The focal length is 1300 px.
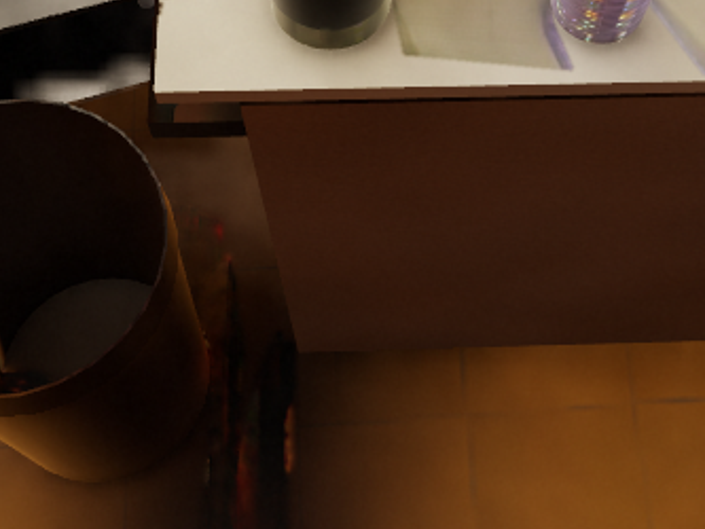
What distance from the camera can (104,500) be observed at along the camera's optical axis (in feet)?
4.988

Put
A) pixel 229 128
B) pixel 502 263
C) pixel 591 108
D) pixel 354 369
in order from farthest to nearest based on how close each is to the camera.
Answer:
1. pixel 354 369
2. pixel 502 263
3. pixel 229 128
4. pixel 591 108

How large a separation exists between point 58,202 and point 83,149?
112 millimetres

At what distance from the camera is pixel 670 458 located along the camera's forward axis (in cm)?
151.5

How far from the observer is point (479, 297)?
1387 mm

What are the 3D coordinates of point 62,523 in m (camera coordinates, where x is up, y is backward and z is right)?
(-0.287, -1.513, -0.322)

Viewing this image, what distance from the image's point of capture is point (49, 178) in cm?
141.8

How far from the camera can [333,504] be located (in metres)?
1.510

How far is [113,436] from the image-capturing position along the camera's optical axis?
1389 mm

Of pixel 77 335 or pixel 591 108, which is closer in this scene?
pixel 591 108

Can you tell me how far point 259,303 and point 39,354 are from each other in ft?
0.857

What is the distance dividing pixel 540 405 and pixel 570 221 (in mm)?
412

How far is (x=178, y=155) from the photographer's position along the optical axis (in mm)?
1662

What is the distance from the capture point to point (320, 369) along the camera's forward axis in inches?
61.54

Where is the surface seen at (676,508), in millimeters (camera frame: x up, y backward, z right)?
(-277, -1496, 369)

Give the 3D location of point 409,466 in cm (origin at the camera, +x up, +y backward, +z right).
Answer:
(-23.0, -152.2, 6.7)

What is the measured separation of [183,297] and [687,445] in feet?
2.004

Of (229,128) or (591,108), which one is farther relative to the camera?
(229,128)

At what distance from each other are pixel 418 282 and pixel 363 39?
1.458ft

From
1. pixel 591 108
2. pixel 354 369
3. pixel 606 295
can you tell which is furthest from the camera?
pixel 354 369

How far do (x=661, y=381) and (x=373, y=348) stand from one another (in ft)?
1.125

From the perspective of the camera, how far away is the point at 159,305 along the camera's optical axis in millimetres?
1261
